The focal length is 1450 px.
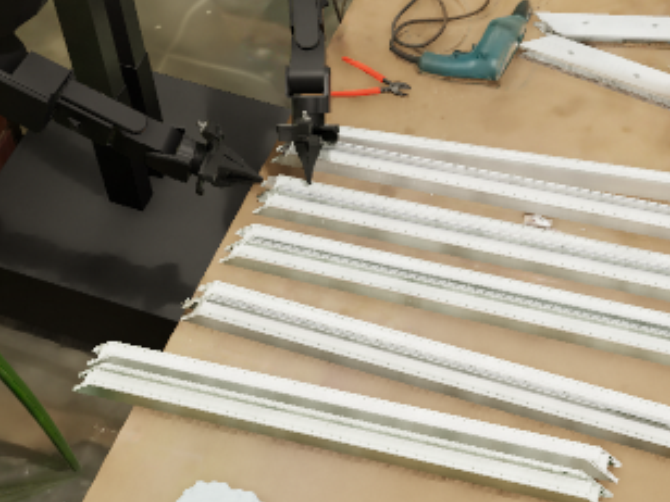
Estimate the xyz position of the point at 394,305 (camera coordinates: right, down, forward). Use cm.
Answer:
(9.9, 9.0, 239.1)

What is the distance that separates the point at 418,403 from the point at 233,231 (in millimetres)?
461

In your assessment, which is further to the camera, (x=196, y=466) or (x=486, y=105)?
(x=486, y=105)

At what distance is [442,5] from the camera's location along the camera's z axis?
2.76m

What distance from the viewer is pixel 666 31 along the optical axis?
2672 mm

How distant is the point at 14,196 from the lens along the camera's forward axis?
3172 millimetres

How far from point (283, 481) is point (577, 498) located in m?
0.45

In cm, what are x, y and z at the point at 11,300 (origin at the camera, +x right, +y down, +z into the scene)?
(-69.1, 10.7, 317.0)

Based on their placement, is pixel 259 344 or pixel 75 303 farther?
pixel 75 303

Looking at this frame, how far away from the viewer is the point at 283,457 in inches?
88.20

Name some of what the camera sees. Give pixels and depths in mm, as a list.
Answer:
- white profile (529, 400): 2234 mm

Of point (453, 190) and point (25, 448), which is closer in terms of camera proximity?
point (453, 190)

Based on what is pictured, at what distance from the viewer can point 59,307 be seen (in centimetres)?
310.9

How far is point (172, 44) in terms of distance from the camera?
148.23 inches

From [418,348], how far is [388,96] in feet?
1.90

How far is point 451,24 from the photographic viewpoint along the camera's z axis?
9.034 feet

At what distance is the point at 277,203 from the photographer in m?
2.48

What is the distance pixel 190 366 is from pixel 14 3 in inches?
25.29
